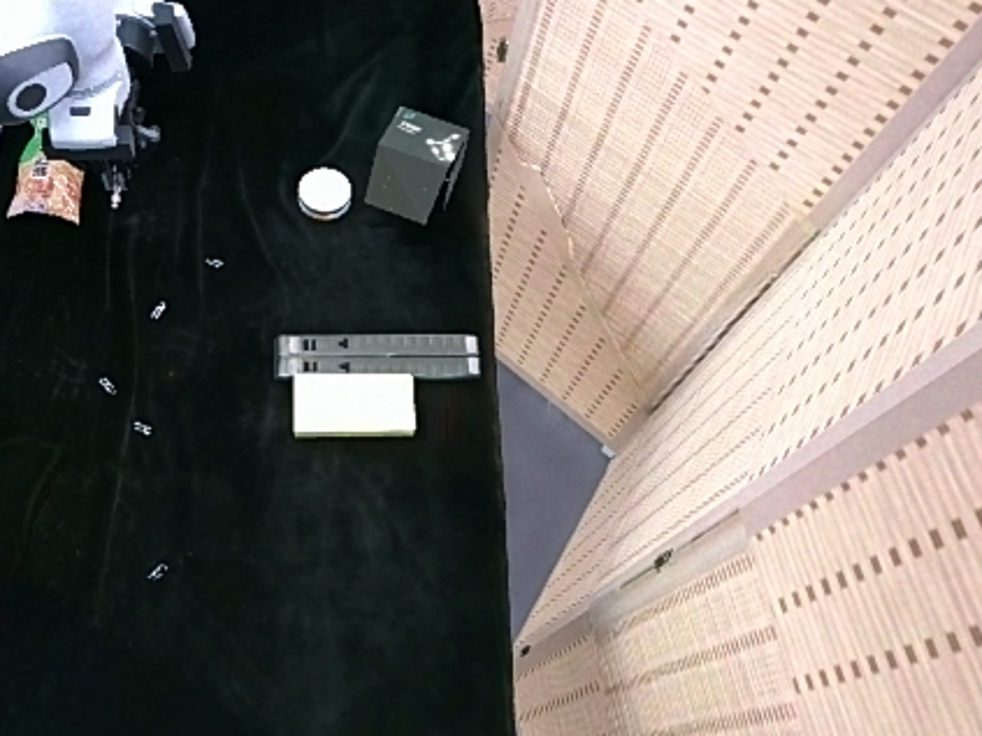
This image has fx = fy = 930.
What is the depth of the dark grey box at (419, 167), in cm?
131.1
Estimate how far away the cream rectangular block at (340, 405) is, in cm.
118.4
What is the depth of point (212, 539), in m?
1.109
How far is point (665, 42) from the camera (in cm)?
120.0
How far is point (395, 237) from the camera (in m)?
1.339
